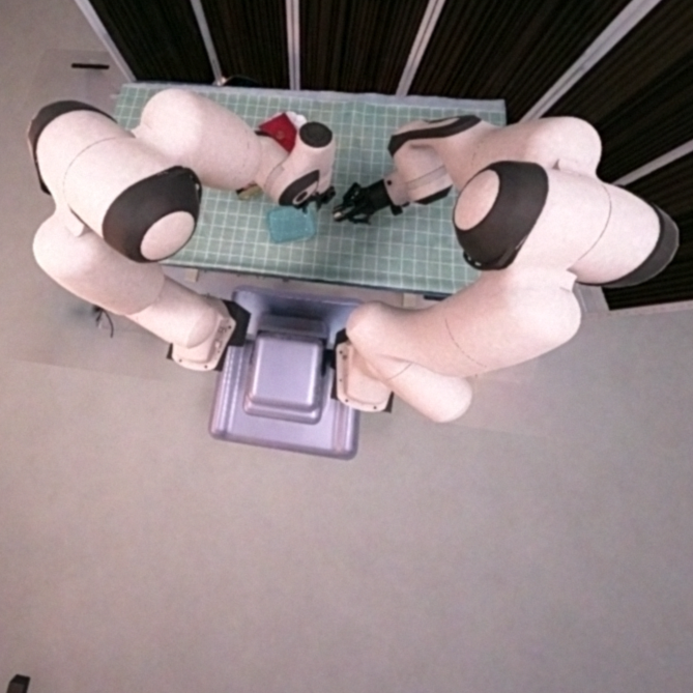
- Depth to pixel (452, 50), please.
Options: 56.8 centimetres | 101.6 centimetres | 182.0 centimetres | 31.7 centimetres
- 101.6 centimetres
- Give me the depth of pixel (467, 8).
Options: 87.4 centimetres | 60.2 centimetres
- 87.4 centimetres
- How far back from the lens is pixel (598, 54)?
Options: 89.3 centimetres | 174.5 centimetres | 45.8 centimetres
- 89.3 centimetres
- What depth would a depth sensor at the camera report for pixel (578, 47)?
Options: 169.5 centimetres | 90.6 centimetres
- 90.6 centimetres
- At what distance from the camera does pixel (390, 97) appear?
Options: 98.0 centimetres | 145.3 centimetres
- 98.0 centimetres
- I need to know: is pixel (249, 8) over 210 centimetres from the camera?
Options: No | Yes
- No
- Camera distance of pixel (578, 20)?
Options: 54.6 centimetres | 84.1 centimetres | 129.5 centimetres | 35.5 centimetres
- 84.1 centimetres
